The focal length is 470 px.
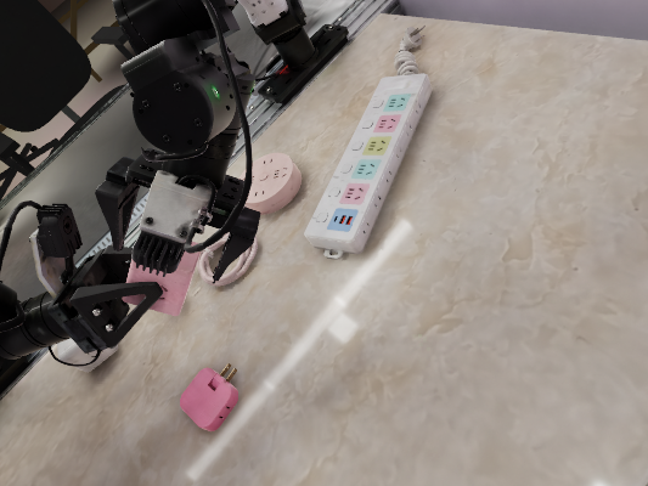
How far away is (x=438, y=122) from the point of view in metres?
0.67

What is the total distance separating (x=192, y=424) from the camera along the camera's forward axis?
55.8 centimetres

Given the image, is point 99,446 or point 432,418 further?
point 99,446

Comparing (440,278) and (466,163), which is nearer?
(440,278)

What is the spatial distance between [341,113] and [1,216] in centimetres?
88.6

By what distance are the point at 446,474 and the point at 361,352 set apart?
147 mm

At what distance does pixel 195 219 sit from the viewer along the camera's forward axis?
369 millimetres

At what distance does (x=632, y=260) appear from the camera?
0.45 metres

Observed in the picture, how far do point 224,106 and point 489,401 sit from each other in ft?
1.13

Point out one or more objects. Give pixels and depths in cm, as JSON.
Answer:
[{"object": "bright pink plug adapter", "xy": [220, 402], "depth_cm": 53.8}, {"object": "white long power strip", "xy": [370, 164], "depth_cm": 63.3}]

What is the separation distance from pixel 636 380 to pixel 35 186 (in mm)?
1238

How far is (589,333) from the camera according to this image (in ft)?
1.41

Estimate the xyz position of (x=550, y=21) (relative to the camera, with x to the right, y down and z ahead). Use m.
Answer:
(0.348, -0.342, 0.731)

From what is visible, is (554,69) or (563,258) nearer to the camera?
(563,258)

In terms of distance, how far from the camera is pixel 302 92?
86.7cm

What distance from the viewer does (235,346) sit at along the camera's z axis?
59.7cm

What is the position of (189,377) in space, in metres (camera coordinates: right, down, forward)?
(-0.173, 0.172, 0.601)

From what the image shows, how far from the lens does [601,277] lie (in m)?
0.45
